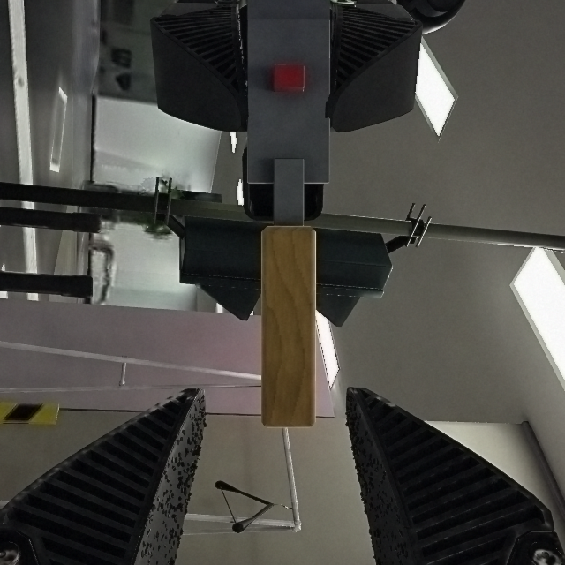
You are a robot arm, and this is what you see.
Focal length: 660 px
- aligned with the point at (390, 3) within 3.5 cm? True or false?
- False
- From the wrist camera view, is the point at (186, 45) on the gripper's left side? True or false?
- True
- Along the gripper's forward direction, how far do the fingertips have left to the point at (390, 3)? Round it.
- 13 cm
